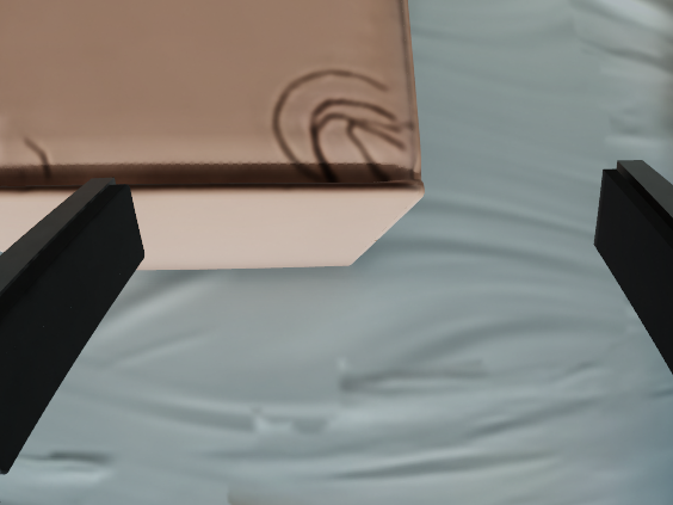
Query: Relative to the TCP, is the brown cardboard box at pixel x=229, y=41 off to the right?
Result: no
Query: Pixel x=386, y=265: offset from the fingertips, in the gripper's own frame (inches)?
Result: The fingertips will meet pixel x=386, y=265 after a gripper-frame move of 0.1 inches right, 3.9 inches down and 6.0 inches forward.
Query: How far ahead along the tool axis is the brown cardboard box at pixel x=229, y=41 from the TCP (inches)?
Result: The forward offset of the brown cardboard box at pixel x=229, y=41 from the gripper's fingertips along the gripper's axis is 3.2 inches.
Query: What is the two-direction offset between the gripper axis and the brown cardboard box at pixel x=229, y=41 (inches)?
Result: The sideways and vertical offset from the gripper's axis to the brown cardboard box at pixel x=229, y=41 is 1.6 inches left and 0.5 inches up.
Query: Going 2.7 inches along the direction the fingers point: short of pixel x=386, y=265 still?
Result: yes
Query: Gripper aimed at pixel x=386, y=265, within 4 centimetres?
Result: no
